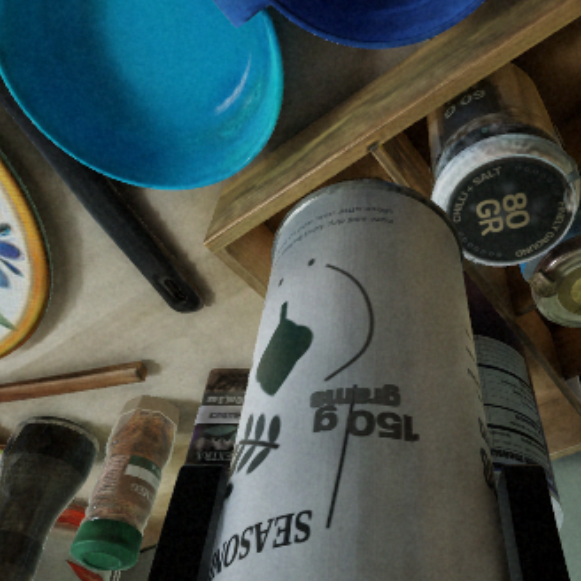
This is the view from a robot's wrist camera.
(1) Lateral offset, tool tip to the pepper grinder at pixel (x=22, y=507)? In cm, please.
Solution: Left 24.5 cm
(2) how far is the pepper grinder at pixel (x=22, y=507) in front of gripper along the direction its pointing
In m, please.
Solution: Approx. 0.162 m
